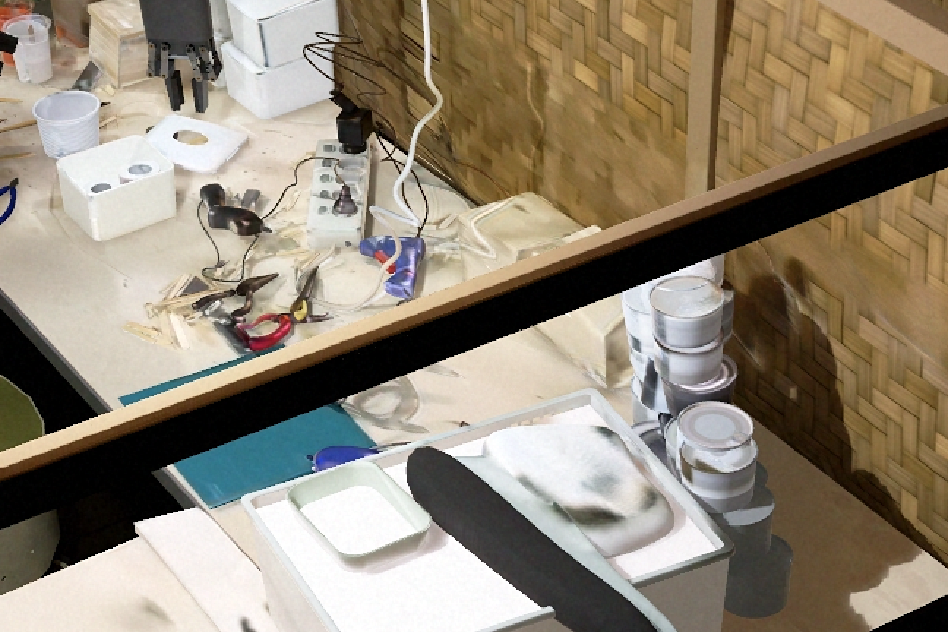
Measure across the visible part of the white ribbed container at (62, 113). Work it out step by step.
True size ≈ 8.6 cm
Edges: (39, 131), (97, 112)
Apparent size = √((97 − 39)² + (131 − 112)²) = 61 px
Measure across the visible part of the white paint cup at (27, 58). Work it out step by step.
True size ≈ 10.3 cm
Edges: (26, 14), (28, 83)
Apparent size = √((28 − 26)² + (83 − 14)²) = 69 px
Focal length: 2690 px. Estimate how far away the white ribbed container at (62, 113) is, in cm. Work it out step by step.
Distance from the camera = focal length × true size ÷ apparent size = 2690 × 8.6 ÷ 61 = 379.2 cm
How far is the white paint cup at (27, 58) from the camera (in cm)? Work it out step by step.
Distance from the camera = focal length × true size ÷ apparent size = 2690 × 10.3 ÷ 69 = 401.6 cm
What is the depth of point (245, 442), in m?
3.216
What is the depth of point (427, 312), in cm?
226.0
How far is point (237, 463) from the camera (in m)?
3.181
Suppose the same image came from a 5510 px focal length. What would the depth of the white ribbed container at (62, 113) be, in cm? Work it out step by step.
Distance from the camera = focal length × true size ÷ apparent size = 5510 × 8.6 ÷ 61 = 776.8 cm
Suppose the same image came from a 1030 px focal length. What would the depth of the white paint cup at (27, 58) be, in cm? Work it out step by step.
Distance from the camera = focal length × true size ÷ apparent size = 1030 × 10.3 ÷ 69 = 153.8 cm
